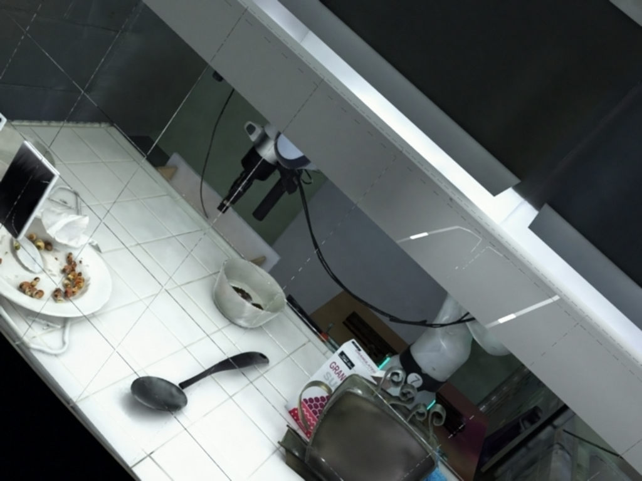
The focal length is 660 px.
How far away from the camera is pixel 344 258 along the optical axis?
273.4cm

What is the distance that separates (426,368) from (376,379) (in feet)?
1.400

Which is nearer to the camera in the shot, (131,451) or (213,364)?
(131,451)

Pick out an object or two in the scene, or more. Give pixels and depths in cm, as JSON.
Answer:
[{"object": "black serving spoon", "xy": [162, 391], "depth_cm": 96.8}, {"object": "white paper", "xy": [57, 227], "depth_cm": 96.8}, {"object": "bowl", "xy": [236, 295], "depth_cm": 117.9}]

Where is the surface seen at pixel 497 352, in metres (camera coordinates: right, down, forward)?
(0.368, 0.233, 1.373)

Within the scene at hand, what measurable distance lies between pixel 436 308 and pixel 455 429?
0.907 metres

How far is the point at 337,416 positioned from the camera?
97.5 cm

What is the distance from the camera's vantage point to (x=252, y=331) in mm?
1249

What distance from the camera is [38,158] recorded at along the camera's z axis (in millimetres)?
811

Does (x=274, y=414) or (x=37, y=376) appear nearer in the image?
(x=37, y=376)

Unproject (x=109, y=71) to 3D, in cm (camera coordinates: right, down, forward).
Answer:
(-97.9, -78.2, 304.4)

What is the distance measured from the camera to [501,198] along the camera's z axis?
0.887m

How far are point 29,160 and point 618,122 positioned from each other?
0.736 m

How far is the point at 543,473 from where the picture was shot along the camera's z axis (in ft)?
5.492

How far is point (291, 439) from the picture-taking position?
1034mm

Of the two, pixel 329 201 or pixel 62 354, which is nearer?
pixel 62 354

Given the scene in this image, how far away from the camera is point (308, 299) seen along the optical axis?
2.824m

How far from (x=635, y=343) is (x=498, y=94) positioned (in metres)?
0.369
